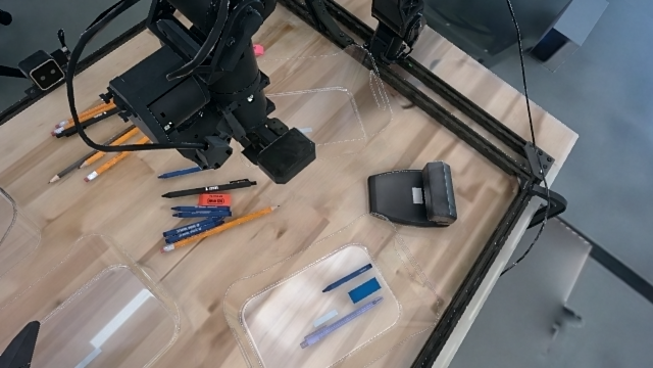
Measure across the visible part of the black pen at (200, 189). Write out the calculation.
Actual size: about 14.6 cm
Edges: (161, 195), (255, 181)
Size in pixels = sqrt((255 - 161)^2 + (195 - 181)^2) = 95 px
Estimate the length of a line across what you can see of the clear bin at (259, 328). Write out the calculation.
Actual size: about 25.7 cm
Edges: (241, 354), (417, 263)
Size in pixels = sqrt((417 - 241)^2 + (354 - 263)^2) = 198 px
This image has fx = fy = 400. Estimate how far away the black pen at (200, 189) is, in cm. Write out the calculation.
Depth = focal length * actual size / size in pixels = 400 * 14.6 / 95 = 61.5 cm
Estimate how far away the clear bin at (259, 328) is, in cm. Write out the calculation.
Depth = focal length * actual size / size in pixels = 400 * 25.7 / 198 = 51.9 cm
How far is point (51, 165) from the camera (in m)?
0.616
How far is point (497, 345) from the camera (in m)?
1.491
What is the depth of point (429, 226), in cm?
66.7
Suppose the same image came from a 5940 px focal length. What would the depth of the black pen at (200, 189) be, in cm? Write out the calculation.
Depth = focal length * actual size / size in pixels = 5940 * 14.6 / 95 = 912.9 cm
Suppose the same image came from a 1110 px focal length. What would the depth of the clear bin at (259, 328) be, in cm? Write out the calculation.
Depth = focal length * actual size / size in pixels = 1110 * 25.7 / 198 = 144.1 cm
